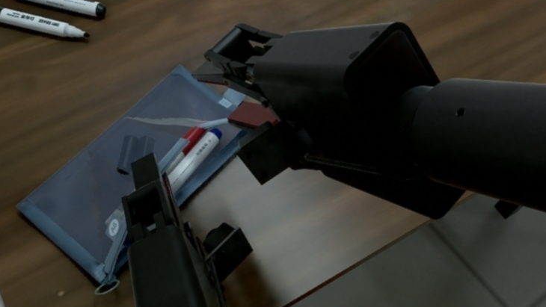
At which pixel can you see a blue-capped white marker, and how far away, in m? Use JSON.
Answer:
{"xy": [190, 161], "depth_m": 0.586}

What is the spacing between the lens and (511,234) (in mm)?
1405

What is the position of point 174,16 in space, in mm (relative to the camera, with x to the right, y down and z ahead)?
(-118, -165, 701)

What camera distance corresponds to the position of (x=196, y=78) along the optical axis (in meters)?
0.46

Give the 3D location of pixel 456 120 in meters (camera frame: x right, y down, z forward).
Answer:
(0.071, -0.013, 0.231)

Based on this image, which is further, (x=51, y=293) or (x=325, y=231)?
(x=325, y=231)

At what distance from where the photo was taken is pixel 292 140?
13.52 inches

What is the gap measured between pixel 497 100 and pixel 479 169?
26 millimetres

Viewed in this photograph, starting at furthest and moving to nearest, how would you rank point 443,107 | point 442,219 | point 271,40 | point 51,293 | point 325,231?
point 442,219
point 325,231
point 51,293
point 271,40
point 443,107

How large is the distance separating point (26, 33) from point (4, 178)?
18.9 centimetres

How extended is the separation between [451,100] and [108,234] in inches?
15.21

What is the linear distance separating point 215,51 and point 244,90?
0.107ft

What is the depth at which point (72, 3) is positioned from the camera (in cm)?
68.1

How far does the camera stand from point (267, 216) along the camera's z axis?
1.911 feet

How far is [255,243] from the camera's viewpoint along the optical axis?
0.57 m

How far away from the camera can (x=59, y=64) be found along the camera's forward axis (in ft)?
2.15

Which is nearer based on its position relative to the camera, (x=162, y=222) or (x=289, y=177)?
(x=162, y=222)

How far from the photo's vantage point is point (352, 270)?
133.8cm
